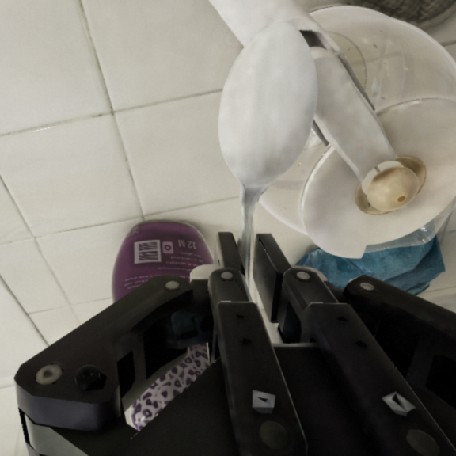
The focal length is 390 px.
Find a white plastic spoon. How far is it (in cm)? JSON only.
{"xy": [274, 78], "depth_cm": 11.7}
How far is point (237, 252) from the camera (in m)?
0.15
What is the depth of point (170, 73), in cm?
30.1
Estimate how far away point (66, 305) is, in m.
0.46
